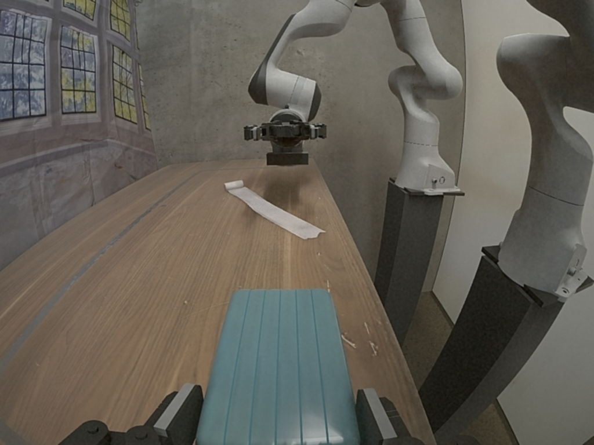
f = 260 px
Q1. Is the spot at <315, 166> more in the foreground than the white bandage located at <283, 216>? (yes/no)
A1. No

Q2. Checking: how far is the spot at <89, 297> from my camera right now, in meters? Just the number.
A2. 0.279

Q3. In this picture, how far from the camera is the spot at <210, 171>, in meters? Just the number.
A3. 0.986

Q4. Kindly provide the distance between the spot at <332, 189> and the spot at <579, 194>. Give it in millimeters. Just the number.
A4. 1115

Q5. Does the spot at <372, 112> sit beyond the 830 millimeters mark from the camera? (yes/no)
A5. Yes

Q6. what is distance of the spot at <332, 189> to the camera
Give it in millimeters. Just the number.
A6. 1294

